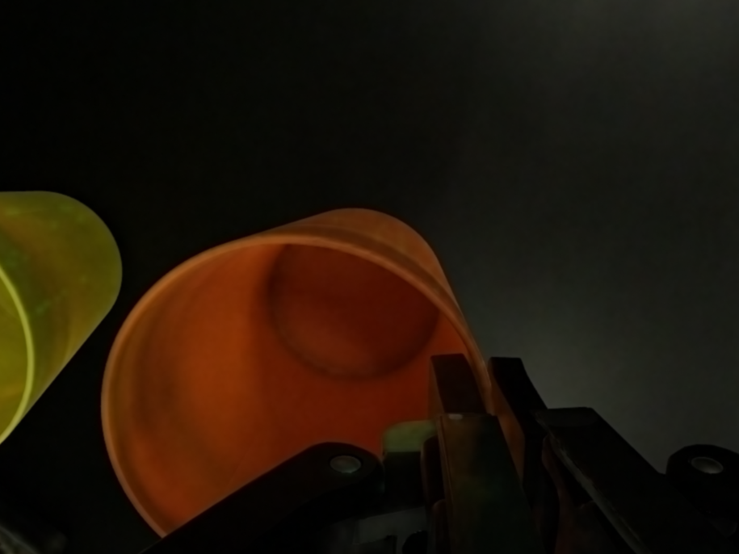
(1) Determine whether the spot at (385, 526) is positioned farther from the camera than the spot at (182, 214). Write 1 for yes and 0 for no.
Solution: 0
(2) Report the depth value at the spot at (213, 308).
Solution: 202 mm
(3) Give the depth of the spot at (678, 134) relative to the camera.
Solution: 262 mm
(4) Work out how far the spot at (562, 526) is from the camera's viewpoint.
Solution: 121 mm
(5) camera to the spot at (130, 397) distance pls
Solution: 170 mm
